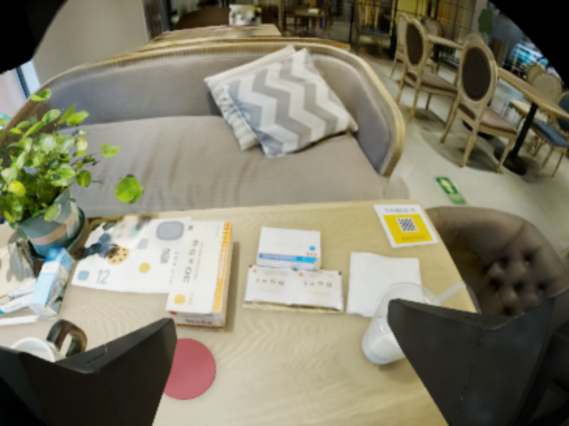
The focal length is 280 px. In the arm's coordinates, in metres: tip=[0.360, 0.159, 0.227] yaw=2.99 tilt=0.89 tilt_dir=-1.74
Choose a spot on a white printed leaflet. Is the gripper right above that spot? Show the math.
White printed leaflet: pixel (123, 276)
Spot straight below the gripper: (268, 405)
Gap right in the image ~ -0.233 m
Gap up in the image ~ 0.205 m
Image right, in the arm's axes = (cos(yaw), sin(yaw)) = (cos(2.99), sin(2.99)) = (-0.989, 0.151)
Image up, in the arm's axes = (-sin(yaw), cos(yaw)) = (-0.151, -0.989)
Move = gap right * image right + gap up * image up = -0.233 * (-0.989, 0.151) + 0.205 * (-0.151, -0.989) = (0.199, -0.238) m
Goal = tip + move = (0.360, 0.159) + (0.199, -0.238) = (0.559, -0.079) m
Distance to move = sqrt(0.199**2 + (-0.238)**2) = 0.310 m
Lined up (within 0.02 m)? 0.310 >= 0.02, so no
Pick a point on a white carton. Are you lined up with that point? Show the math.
White carton: pixel (205, 248)
Spot straight below the gripper: (268, 405)
Gap right in the image ~ -0.081 m
Gap up in the image ~ 0.223 m
Image right, in the arm's axes = (cos(yaw), sin(yaw)) = (cos(2.99), sin(2.99)) = (-0.989, 0.151)
Image up, in the arm's axes = (-sin(yaw), cos(yaw)) = (-0.151, -0.989)
Move = gap right * image right + gap up * image up = -0.081 * (-0.989, 0.151) + 0.223 * (-0.151, -0.989) = (0.046, -0.233) m
Goal = tip + move = (0.360, 0.159) + (0.046, -0.233) = (0.406, -0.074) m
Distance to move = sqrt(0.046**2 + (-0.233)**2) = 0.237 m
Lined up (within 0.02 m)? 0.237 >= 0.02, so no
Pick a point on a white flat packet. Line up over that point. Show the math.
White flat packet: pixel (289, 289)
Spot straight below the gripper: (268, 405)
Gap right in the image ~ 0.044 m
Gap up in the image ~ 0.171 m
Image right, in the arm's axes = (cos(yaw), sin(yaw)) = (cos(2.99), sin(2.99)) = (-0.989, 0.151)
Image up, in the arm's axes = (-sin(yaw), cos(yaw)) = (-0.151, -0.989)
Move = gap right * image right + gap up * image up = 0.044 * (-0.989, 0.151) + 0.171 * (-0.151, -0.989) = (-0.069, -0.162) m
Goal = tip + move = (0.360, 0.159) + (-0.069, -0.162) = (0.291, -0.003) m
Distance to move = sqrt((-0.069)**2 + (-0.162)**2) = 0.176 m
Lined up before moving (within 0.02 m)? 0.176 >= 0.02, so no
